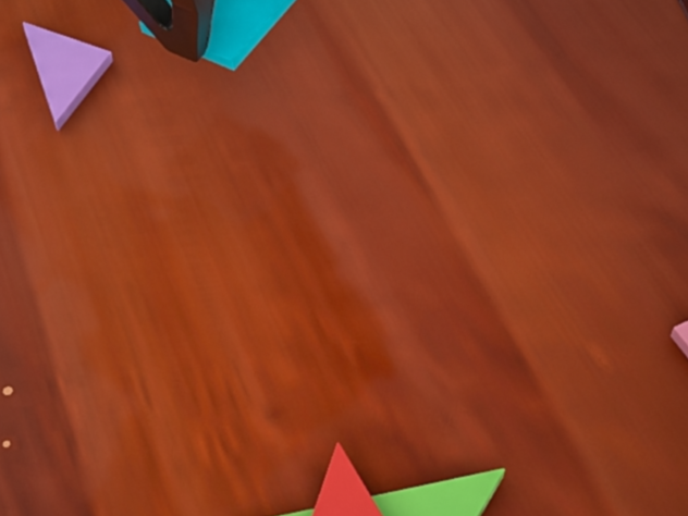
distance from camera to point <451, 511> = 353 mm.
est. distance point <47, 85> to point <183, 5> = 92 mm.
extra depth of point <47, 85> over point <322, 510> = 97 mm.
camera depth of point <201, 38> = 393 mm.
point <183, 5>/point <52, 53> closer to camera = Point <183, 5>.
point <39, 50> observed depth = 454 mm.
3D dist point <52, 53> to point <451, 511> = 217 mm.
